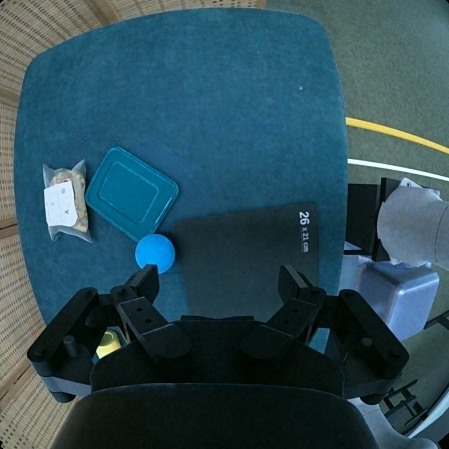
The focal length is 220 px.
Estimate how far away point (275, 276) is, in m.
0.37
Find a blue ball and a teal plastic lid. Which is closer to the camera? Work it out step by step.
Blue ball: at (162, 247), depth ≈ 30.5 cm
Teal plastic lid: at (127, 196), depth ≈ 33.9 cm
Depths: 30.5 < 33.9
Closer to the camera: blue ball
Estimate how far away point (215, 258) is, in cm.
36.1
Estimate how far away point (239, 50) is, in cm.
29.9
